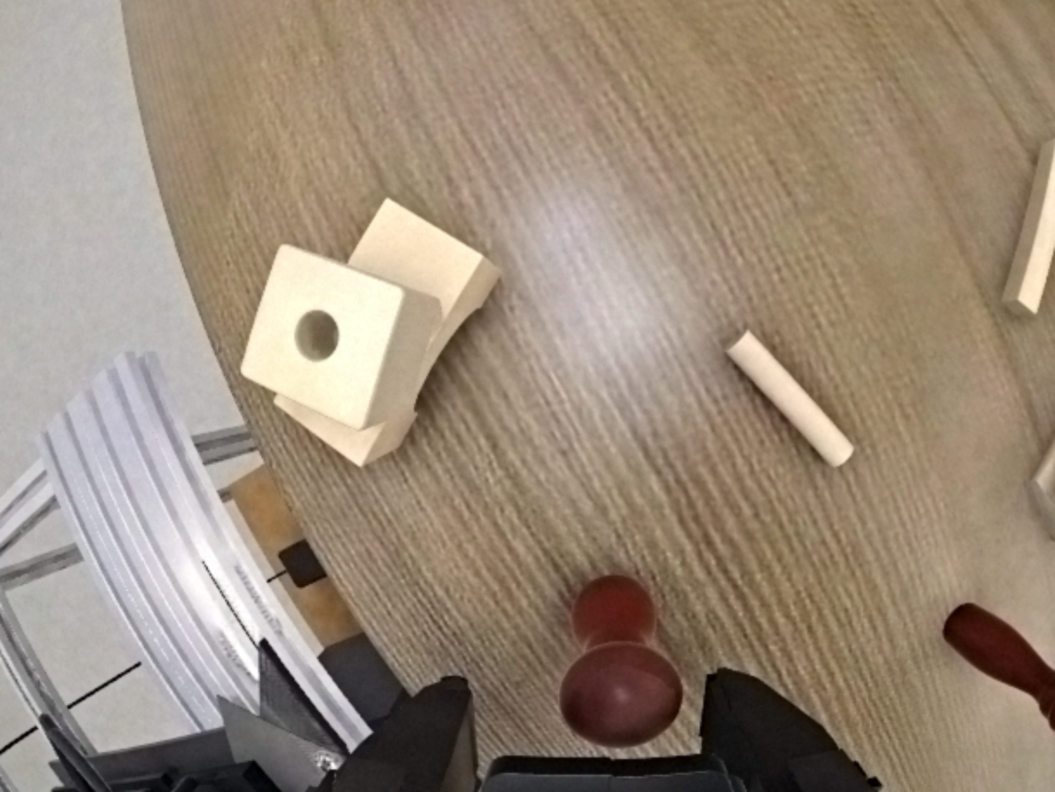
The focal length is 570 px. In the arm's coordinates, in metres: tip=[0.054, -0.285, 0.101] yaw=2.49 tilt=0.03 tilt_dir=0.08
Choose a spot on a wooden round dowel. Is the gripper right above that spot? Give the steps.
Wooden round dowel: at (813, 430)
Spot straight below the gripper: (590, 697)
Gap right in the image ≈ 0.062 m
Gap up in the image ≈ 0.060 m
Image right, in the arm's axes = (cos(yaw), sin(yaw)) = (cos(2.49), sin(2.49)) = (-0.795, 0.606)
Image up, in the arm's axes = (-sin(yaw), cos(yaw)) = (-0.606, -0.795)
Move = gap right × image right + gap up × image up = 0.062 × (-0.795, 0.606) + 0.060 × (-0.606, -0.795) = (-0.086, -0.010) m
Target = tip + move = (0.054, -0.285) + (-0.086, -0.010) = (-0.032, -0.295) m
Distance to move = √((-0.086)² + (-0.010)²) = 0.087 m
Lined up (within 0.02 m)? 0.087 ≥ 0.02, so no
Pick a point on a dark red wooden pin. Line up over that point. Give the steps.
Dark red wooden pin: at (979, 635)
Spot straight below the gripper: (590, 697)
Gap right in the image ≈ 0.127 m
Gap up in the image ≈ -0.011 m, after correcting for the viewing angle (in raw pixels, the point is above the landing spot)
Image right, in the arm's axes = (cos(yaw), sin(yaw)) = (cos(2.49), sin(2.49)) = (-0.795, 0.606)
Image up, in the arm's axes = (-sin(yaw), cos(yaw)) = (-0.606, -0.795)
Move = gap right × image right + gap up × image up = 0.127 × (-0.795, 0.606) + (-0.011) × (-0.606, -0.795) = (-0.094, 0.086) m
Target = tip + move = (0.054, -0.285) + (-0.094, 0.086) = (-0.040, -0.199) m
Distance to move = √((-0.094)² + 0.086²) = 0.127 m
Lined up already (within 0.02 m)? 0.127 ≥ 0.02, so no
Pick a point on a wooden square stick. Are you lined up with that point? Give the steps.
Wooden square stick: at (1050, 193)
Spot straight below the gripper: (590, 697)
Gap right in the image ≈ 0.163 m
Gap up in the image ≈ 0.136 m
Image right, in the arm's axes = (cos(yaw), sin(yaw)) = (cos(2.49), sin(2.49)) = (-0.795, 0.606)
Image up, in the arm's axes = (-sin(yaw), cos(yaw)) = (-0.606, -0.795)
Move = gap right × image right + gap up × image up = 0.163 × (-0.795, 0.606) + 0.136 × (-0.606, -0.795) = (-0.212, -0.009) m
Target = tip + move = (0.054, -0.285) + (-0.212, -0.009) = (-0.158, -0.294) m
Distance to move = √((-0.212)² + (-0.009)²) = 0.212 m
Lined up (within 0.02 m)? 0.212 ≥ 0.02, so no
